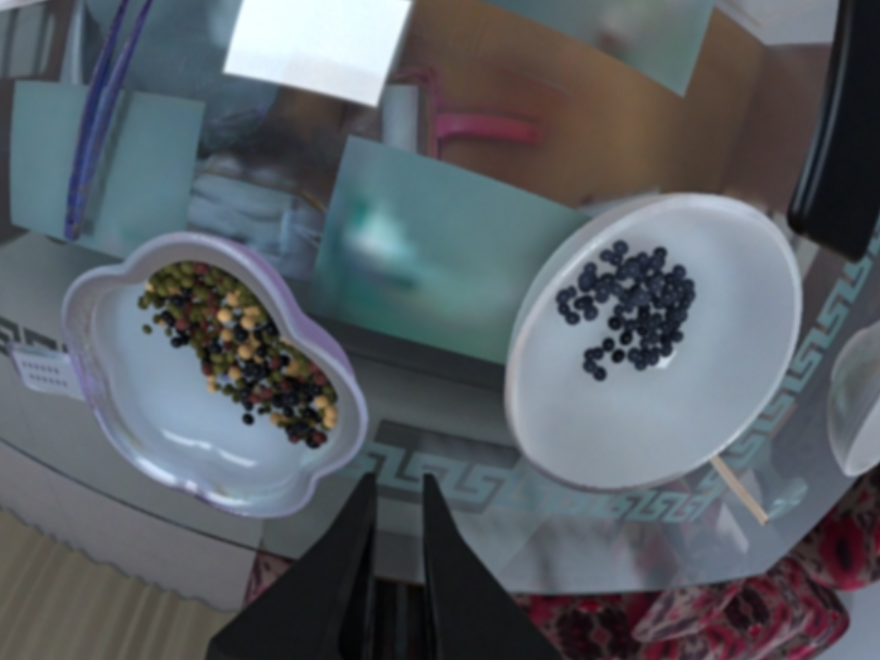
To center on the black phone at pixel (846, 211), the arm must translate right.
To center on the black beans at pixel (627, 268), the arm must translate right.
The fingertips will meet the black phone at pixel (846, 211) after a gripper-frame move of 22.3 cm right, 8.5 cm up and 6.1 cm forward.
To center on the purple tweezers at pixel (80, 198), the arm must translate left.
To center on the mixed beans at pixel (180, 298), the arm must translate left.
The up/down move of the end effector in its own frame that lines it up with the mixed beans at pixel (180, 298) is 4.0 cm up.
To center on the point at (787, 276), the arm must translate right.
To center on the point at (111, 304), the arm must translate left.
